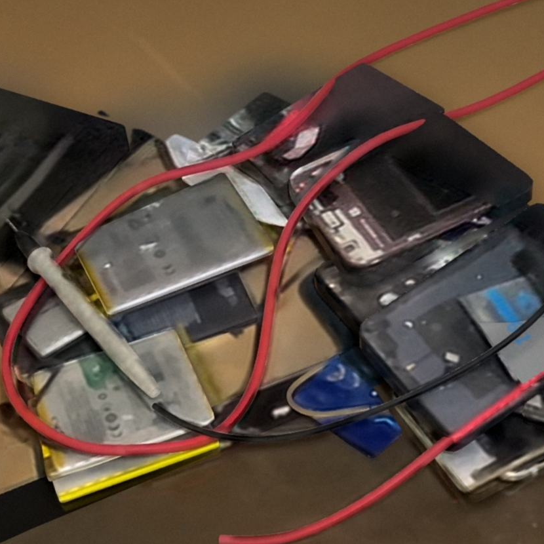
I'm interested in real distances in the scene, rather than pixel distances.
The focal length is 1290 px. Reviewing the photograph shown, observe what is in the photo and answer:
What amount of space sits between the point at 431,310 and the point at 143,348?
13.5 centimetres

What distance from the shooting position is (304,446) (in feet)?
1.862

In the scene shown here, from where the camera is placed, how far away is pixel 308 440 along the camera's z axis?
1.869 feet

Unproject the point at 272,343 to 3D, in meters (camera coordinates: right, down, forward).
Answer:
(0.000, 0.034, 0.618)

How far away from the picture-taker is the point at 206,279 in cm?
63.7

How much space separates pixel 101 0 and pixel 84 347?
30.9 cm

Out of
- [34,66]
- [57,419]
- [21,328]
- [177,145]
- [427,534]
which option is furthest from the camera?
[34,66]

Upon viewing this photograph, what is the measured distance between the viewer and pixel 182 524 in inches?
21.48

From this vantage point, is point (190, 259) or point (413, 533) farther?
point (190, 259)

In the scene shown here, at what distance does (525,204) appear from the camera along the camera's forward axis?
0.646 metres

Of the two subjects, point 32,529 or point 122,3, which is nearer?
point 32,529

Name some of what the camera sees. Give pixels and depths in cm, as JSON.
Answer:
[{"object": "silver phone battery", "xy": [212, 244], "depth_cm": 63.6}, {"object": "off-white test probe", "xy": [50, 272], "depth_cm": 62.4}]

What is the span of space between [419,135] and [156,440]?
0.727 feet

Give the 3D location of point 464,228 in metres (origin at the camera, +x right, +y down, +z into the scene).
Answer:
(0.094, -0.021, 0.628)

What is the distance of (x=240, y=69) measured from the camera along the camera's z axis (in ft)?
2.532

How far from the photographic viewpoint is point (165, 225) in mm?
647

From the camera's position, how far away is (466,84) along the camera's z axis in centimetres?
74.0
